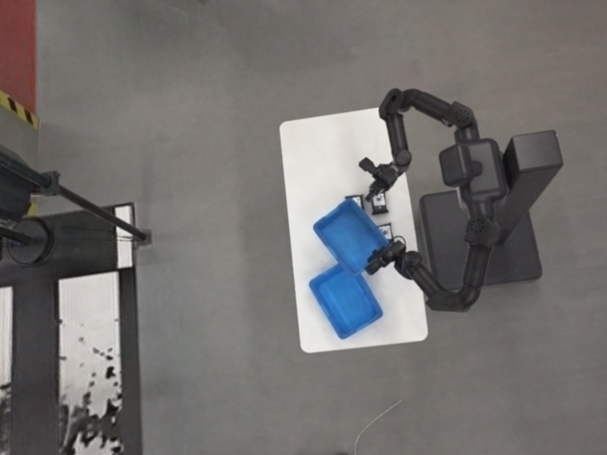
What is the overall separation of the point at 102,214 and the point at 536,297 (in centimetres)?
250.5

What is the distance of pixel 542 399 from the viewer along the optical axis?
3.393m

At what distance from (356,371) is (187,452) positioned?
1103 millimetres

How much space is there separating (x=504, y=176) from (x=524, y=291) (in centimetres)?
143.1

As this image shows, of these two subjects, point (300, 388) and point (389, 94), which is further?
point (300, 388)

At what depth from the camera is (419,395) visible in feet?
11.447

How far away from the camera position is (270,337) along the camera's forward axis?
12.120ft

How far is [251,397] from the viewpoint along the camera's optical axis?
3619 millimetres

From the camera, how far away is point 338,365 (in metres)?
3.595

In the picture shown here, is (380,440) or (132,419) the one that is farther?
(132,419)

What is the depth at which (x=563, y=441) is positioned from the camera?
10.910 ft

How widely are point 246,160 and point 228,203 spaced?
0.312m

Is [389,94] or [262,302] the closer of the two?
[389,94]

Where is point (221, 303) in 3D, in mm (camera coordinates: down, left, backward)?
(472, 505, -3789)

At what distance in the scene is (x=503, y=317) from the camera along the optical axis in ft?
11.587

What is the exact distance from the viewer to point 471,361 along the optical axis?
349.7 centimetres

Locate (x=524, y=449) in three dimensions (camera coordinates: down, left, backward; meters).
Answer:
(1.216, -1.206, -3.341)

